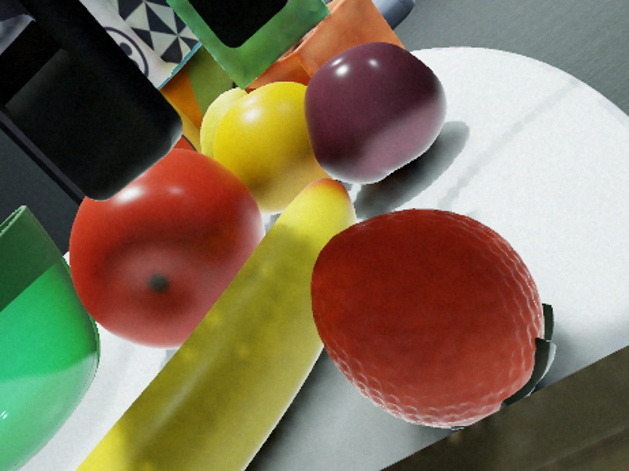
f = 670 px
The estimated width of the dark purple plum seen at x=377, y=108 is 0.050 m.
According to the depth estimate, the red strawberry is 0.115 m from the camera.
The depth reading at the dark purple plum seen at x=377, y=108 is 0.227 m.
